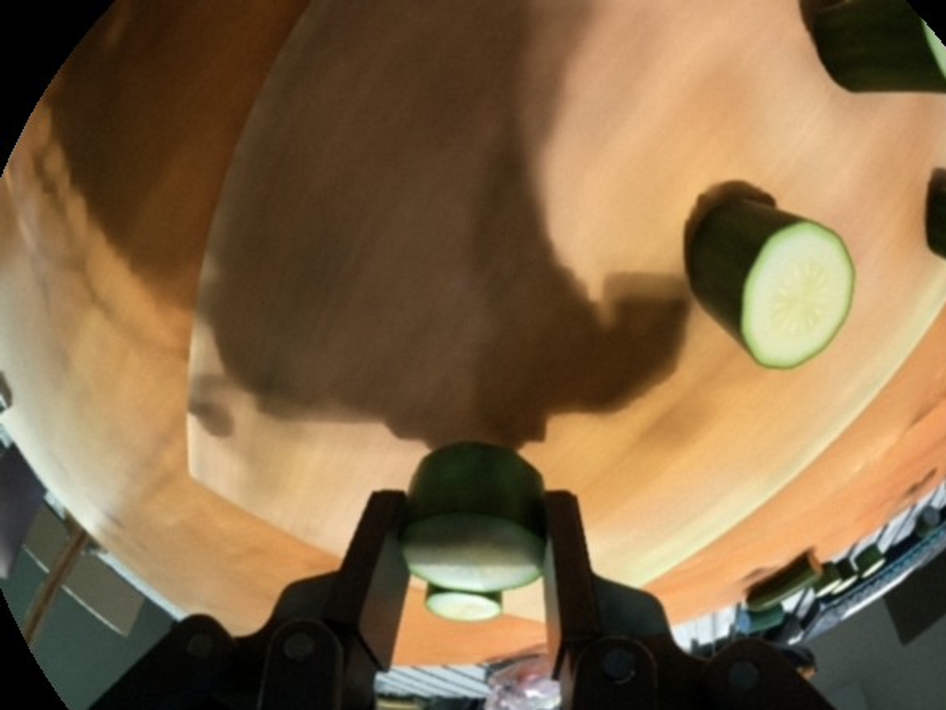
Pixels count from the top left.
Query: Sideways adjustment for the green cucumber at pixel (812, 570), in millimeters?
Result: Right: 234 mm
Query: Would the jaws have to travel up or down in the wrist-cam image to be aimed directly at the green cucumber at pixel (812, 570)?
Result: Down
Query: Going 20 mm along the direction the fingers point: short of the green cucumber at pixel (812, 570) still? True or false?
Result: True
